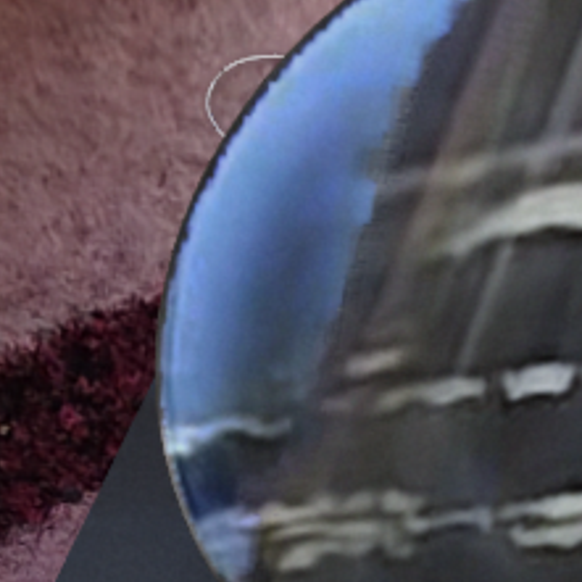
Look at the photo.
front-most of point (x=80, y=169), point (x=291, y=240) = point (x=291, y=240)
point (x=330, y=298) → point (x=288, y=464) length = 9.6 centimetres
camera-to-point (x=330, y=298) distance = 28.5 centimetres
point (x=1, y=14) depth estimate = 69.4 centimetres
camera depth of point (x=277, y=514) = 33.7 centimetres
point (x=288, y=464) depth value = 32.4 centimetres
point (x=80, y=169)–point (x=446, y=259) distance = 64.7 centimetres
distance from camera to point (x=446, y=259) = 27.5 centimetres
